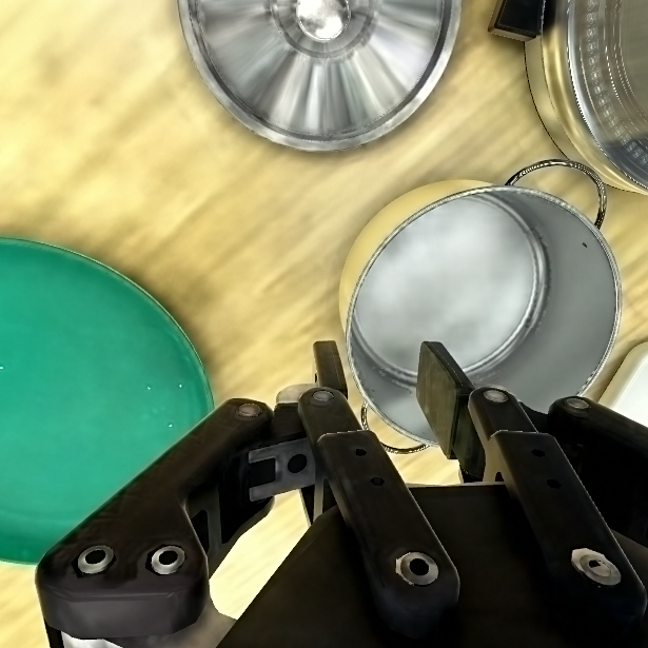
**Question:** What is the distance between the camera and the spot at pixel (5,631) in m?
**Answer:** 0.329 metres

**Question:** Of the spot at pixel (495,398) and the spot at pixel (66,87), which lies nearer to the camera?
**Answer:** the spot at pixel (495,398)

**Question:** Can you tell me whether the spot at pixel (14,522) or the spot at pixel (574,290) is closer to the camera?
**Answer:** the spot at pixel (574,290)

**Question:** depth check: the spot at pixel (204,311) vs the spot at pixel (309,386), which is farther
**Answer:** the spot at pixel (204,311)

